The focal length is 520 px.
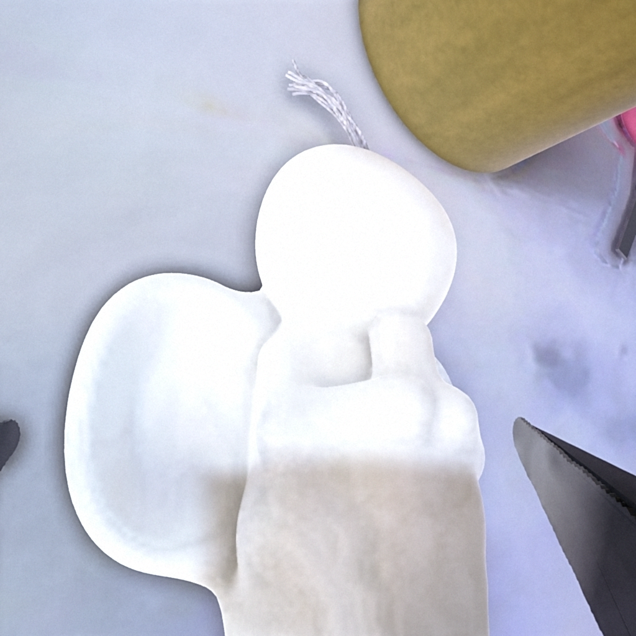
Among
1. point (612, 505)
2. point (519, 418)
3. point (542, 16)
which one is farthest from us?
point (542, 16)

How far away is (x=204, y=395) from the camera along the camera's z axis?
4.40 inches

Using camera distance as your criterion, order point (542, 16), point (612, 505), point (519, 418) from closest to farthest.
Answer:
point (612, 505), point (519, 418), point (542, 16)

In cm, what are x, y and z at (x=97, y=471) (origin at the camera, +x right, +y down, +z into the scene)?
(-3.9, 2.7, 9.2)

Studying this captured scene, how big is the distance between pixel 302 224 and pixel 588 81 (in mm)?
94

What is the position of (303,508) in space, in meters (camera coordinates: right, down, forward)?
(-0.002, 0.029, 0.078)

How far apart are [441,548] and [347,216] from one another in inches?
2.34

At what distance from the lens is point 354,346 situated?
10.2cm

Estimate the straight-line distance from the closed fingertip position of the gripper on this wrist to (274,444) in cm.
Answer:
1.6

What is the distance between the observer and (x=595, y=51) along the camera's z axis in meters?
0.130

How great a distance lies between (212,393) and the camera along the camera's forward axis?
11.2 centimetres

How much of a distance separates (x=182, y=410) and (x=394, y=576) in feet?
0.182

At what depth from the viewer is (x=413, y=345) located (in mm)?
93

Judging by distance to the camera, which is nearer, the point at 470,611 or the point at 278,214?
the point at 470,611

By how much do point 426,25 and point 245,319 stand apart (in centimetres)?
10.2

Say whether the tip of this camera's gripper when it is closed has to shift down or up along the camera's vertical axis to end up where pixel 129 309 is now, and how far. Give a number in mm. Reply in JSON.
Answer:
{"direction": "up", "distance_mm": 20}

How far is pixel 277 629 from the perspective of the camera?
79 mm

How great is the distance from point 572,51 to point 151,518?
145mm

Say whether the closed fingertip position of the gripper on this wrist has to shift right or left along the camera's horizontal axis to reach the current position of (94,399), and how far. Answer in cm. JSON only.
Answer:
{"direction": "left", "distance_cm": 3.2}

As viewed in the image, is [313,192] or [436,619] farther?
[313,192]

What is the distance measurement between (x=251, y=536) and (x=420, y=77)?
0.455 ft

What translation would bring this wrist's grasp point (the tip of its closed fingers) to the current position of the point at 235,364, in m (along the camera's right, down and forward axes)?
(-0.009, -0.008, 0.015)

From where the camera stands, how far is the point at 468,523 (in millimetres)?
84

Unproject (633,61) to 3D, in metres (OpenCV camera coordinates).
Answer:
(0.079, -0.064, 0.130)

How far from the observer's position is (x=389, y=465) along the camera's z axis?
0.080m

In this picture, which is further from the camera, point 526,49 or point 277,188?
point 526,49

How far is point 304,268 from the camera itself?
10.2 centimetres
